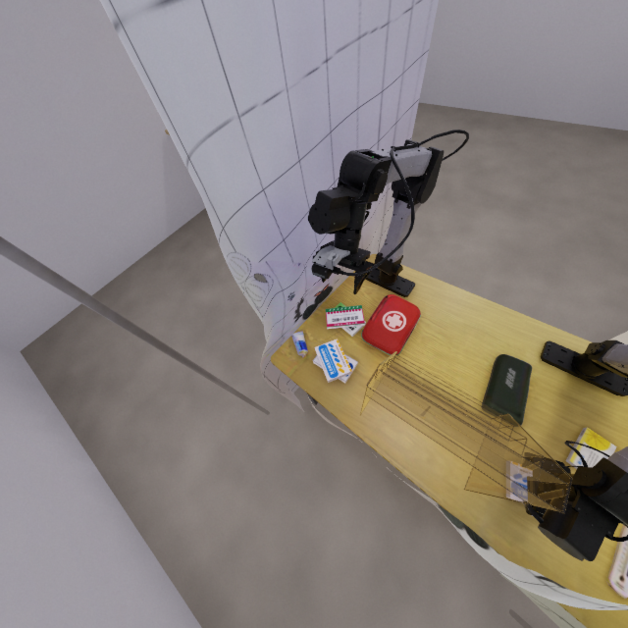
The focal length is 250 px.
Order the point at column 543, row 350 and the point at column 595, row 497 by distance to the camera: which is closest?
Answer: Should be the point at column 595, row 497.
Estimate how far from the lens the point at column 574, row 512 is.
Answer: Close to 403 mm.
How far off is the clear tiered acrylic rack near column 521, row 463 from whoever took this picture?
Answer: The clear tiered acrylic rack near column 521, row 463 sits about 390 mm away.
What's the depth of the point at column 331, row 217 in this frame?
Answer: About 446 mm from the camera.
